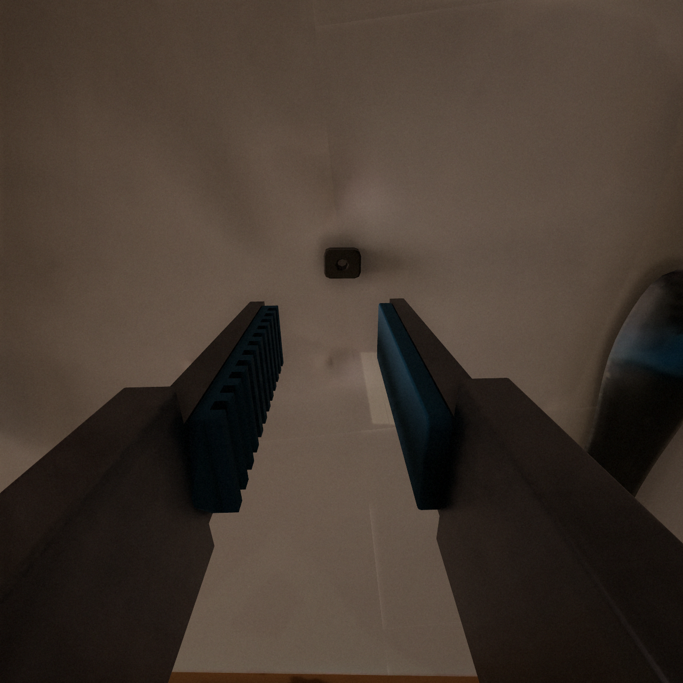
> Tell me if the tool tip is pointed at the spot at pixel (192, 200) with no more than 3 centimeters of miss.
(A) Yes
(B) No
(B)
> Is the spot at pixel (161, 42) positioned less than 7 centimeters from the arm's fingertips?
(A) No
(B) Yes
(A)
> Determine if the end effector, advanced 7.5 centimeters along its pointing direction, would still be short of the spot at pixel (192, 200).
(A) No
(B) Yes
(A)
> In tool terms, how much left/right and up/down until the tool tip points at the spot at pixel (174, 355)?
(A) right by 6.2 centimeters; down by 2.5 centimeters
(B) right by 6.2 centimeters; up by 2.5 centimeters
(C) left by 6.2 centimeters; down by 2.5 centimeters
(D) left by 6.2 centimeters; up by 2.5 centimeters
(C)
> distance from camera to the spot at pixel (174, 355)?
(A) 13.2 centimeters
(B) 9.0 centimeters
(C) 19.4 centimeters
(D) 28.5 centimeters
(A)
